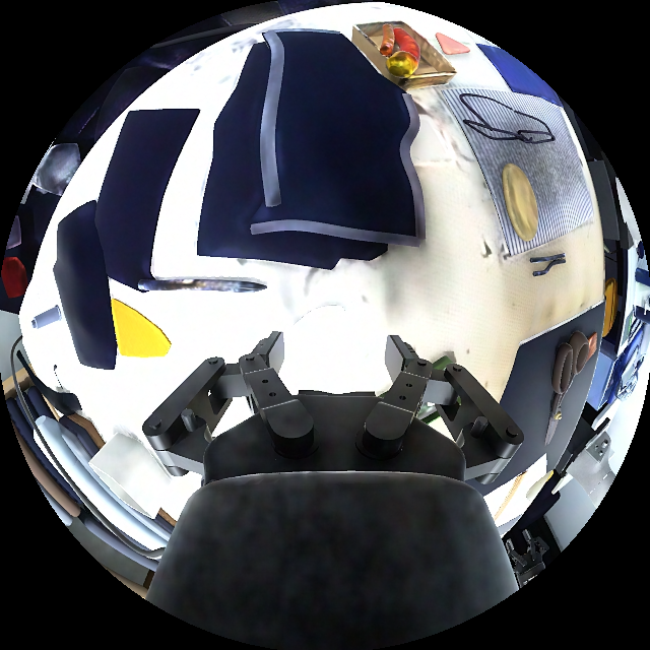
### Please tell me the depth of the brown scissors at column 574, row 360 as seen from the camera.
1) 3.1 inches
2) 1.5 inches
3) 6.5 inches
3)

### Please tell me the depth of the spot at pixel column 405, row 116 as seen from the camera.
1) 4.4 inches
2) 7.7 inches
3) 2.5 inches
1)

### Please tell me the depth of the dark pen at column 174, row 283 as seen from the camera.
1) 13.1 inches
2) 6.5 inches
2)

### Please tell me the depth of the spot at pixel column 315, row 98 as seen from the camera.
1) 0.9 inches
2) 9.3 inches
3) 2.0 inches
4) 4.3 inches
4)

